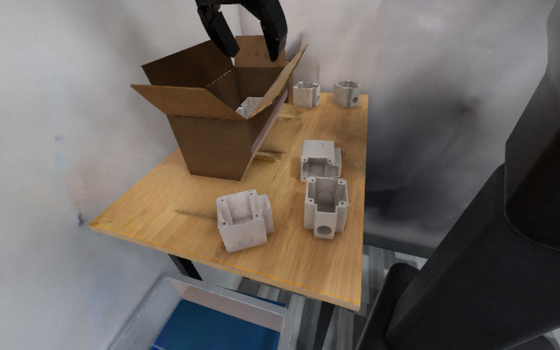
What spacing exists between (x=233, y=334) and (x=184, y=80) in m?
0.574

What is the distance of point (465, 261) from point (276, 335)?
43.1cm

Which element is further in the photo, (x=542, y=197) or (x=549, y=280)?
(x=549, y=280)

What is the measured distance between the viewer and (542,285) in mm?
280

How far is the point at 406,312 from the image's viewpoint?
532mm

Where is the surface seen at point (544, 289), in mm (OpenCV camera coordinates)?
(338, 146, 281)

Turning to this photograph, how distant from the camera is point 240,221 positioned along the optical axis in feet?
1.093

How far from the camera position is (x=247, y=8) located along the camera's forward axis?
0.917 ft

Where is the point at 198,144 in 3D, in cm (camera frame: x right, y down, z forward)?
(-14.0, -5.2, 37.5)

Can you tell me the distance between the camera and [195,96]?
0.280m

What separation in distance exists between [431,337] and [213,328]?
50.0 cm

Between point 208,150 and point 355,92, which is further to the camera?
point 355,92

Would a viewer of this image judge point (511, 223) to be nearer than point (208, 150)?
Yes

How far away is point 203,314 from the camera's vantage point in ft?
1.870

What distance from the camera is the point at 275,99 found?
11.84 inches

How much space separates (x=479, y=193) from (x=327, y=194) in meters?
0.290

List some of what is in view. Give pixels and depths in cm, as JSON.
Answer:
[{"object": "cardboard box", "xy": [224, 141], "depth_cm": 35.6}, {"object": "junction box", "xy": [325, 194], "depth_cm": 34.1}, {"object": "clear plastic bin", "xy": [175, 288], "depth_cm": 55.8}]

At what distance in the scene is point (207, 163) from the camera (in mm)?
399
